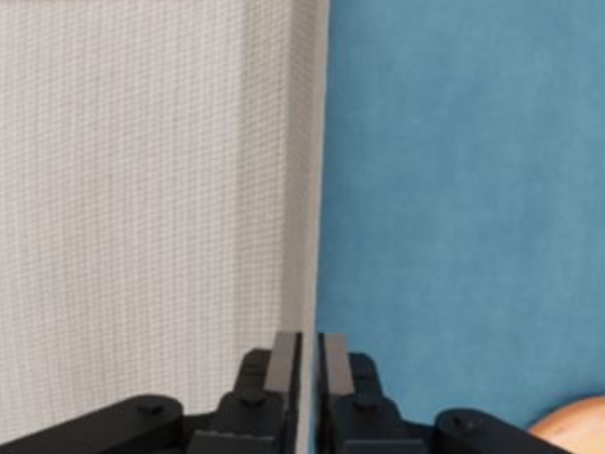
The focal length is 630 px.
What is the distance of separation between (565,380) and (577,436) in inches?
0.90

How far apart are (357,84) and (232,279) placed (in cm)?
7.8

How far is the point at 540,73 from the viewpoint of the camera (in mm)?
207

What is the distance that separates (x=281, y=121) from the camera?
0.190m

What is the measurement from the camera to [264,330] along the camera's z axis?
0.207 meters

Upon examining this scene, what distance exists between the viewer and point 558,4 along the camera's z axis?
20.2 cm

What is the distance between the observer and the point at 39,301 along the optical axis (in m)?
0.221

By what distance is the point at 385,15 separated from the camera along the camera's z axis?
0.668ft

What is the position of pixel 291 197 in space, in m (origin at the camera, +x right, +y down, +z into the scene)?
(-0.003, -0.009, 0.187)

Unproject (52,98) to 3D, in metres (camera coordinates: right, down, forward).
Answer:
(-0.087, -0.044, 0.206)

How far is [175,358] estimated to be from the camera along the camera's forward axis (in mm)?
226

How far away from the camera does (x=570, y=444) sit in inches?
8.75

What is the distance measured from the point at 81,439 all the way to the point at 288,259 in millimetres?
104

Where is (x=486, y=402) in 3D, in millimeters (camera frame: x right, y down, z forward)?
(71, 69, 234)

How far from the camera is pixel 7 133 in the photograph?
0.209 meters

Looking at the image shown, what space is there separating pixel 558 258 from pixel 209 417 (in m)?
0.155

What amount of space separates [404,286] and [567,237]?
0.209 ft
